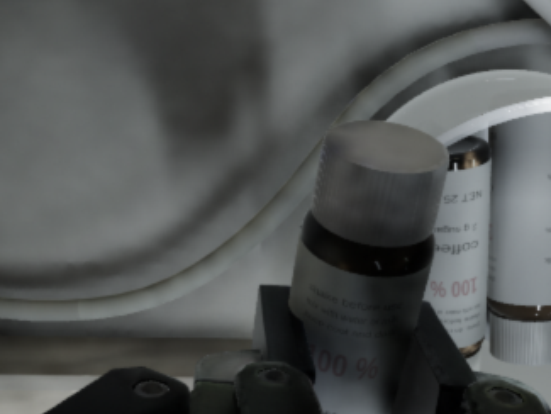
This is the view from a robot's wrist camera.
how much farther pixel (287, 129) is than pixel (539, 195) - 4.0 centimetres.
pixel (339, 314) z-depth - 14.6 centimetres.
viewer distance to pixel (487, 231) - 24.4 centimetres.
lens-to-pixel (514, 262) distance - 24.2 centimetres.
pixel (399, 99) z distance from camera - 27.3 centimetres.
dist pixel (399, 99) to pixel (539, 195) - 5.8 centimetres.
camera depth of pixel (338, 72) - 27.0 centimetres.
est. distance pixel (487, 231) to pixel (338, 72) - 6.8 centimetres.
